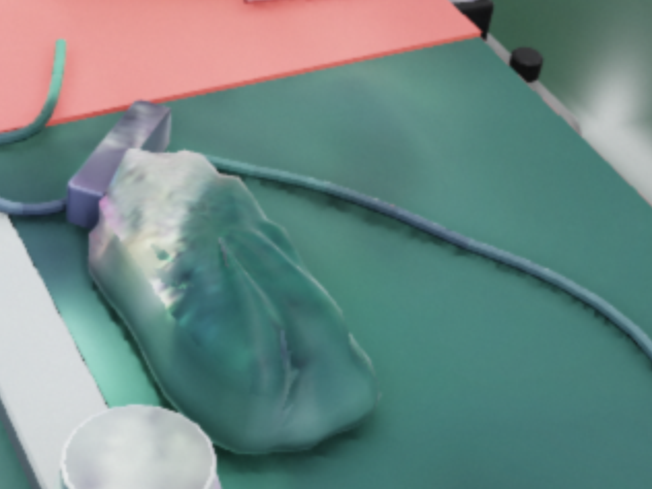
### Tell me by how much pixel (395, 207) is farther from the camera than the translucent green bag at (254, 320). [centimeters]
12.9 cm

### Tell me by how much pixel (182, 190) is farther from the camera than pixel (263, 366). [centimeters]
8.2 cm

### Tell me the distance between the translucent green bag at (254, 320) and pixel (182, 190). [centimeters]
9.2 cm

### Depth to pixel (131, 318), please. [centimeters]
56.2 cm

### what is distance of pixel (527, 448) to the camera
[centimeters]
55.3 cm

